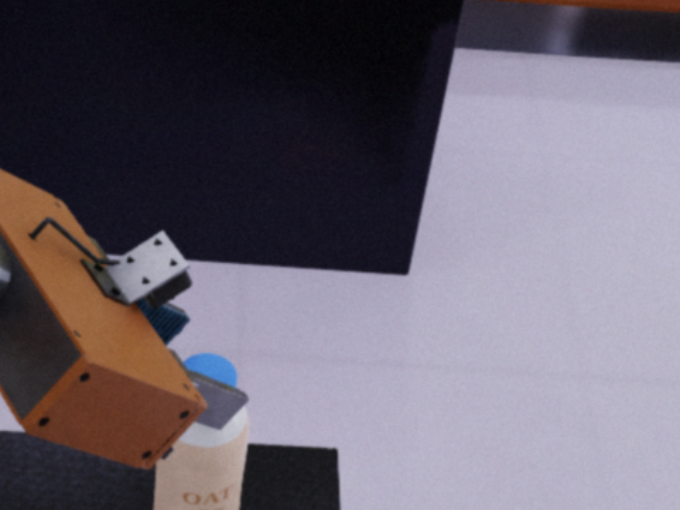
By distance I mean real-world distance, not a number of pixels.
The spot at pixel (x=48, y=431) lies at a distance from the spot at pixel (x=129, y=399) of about 4 cm.
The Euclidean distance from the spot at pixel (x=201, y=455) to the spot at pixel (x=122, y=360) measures 19 cm.
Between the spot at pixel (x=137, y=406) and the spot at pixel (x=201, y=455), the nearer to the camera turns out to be the spot at pixel (x=137, y=406).
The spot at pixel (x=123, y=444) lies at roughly 70 cm from the camera.
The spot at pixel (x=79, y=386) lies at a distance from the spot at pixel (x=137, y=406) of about 4 cm.
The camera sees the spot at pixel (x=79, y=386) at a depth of 66 cm.
